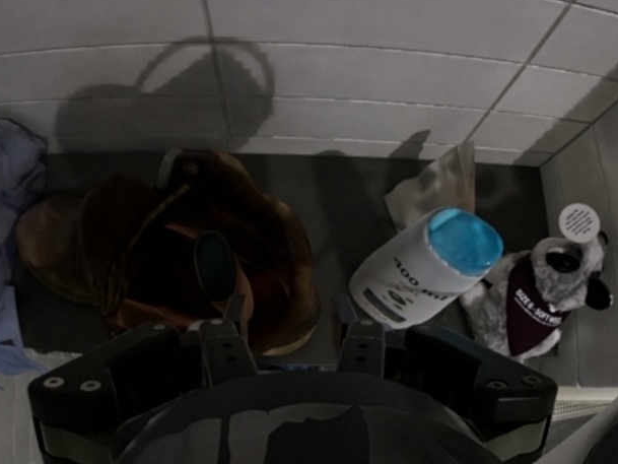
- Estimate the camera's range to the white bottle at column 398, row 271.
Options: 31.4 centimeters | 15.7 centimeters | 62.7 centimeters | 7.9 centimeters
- 31.4 centimeters
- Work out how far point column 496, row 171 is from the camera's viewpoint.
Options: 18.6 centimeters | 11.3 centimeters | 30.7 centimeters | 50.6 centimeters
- 50.6 centimeters
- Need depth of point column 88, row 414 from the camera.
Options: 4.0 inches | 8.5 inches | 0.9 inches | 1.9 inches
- 4.0 inches
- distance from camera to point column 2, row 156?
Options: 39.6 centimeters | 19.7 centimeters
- 39.6 centimeters
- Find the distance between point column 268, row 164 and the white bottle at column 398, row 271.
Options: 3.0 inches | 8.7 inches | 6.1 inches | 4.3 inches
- 8.7 inches
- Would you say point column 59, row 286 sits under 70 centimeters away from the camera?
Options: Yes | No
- Yes
